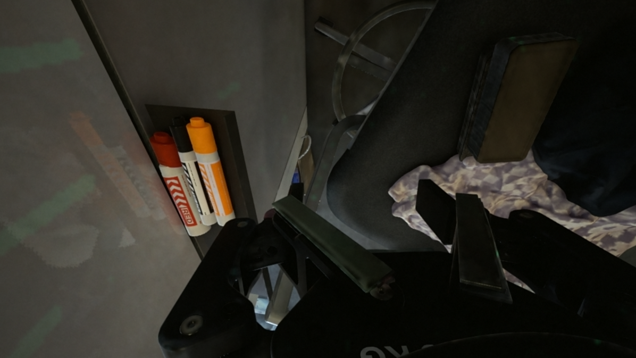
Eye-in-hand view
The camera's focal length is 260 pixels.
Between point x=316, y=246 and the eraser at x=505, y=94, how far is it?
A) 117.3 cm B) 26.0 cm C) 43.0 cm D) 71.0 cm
B

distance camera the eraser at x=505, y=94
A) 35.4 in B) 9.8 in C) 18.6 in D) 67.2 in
B

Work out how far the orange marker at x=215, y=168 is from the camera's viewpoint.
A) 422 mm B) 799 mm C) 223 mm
C

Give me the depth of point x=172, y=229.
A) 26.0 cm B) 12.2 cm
A

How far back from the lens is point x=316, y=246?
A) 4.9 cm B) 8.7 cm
B

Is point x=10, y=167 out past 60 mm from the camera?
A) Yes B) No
A

